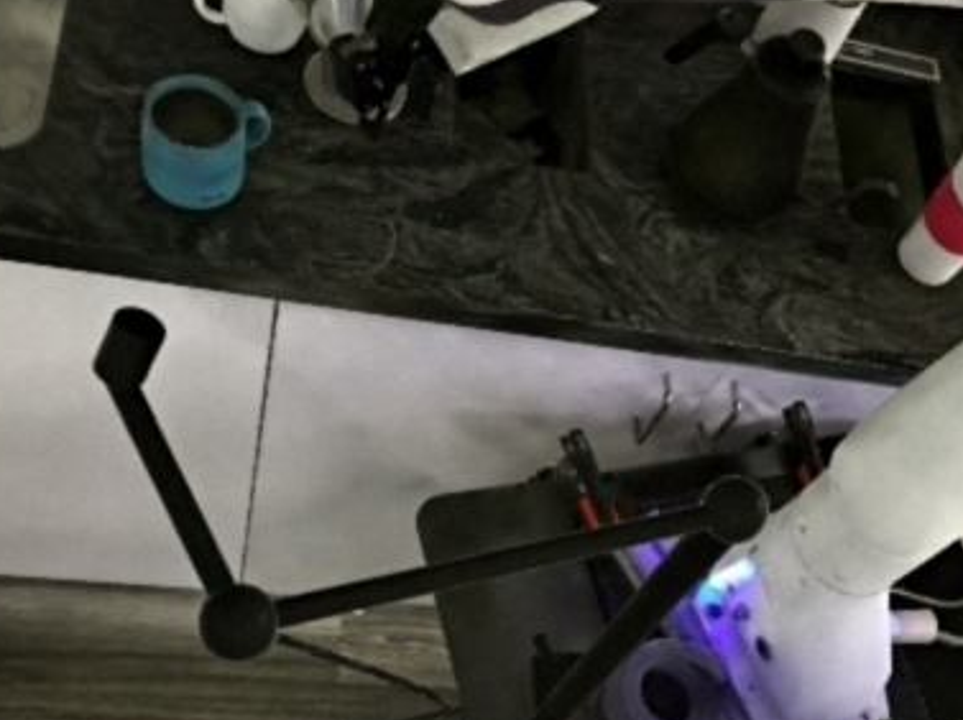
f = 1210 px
Q: In this image, is the blue mug at (190, 116) narrower than 6 cm?
A: No.
Q: i need the depth for the blue mug at (190, 116)
Answer in cm.
A: 106.8 cm.
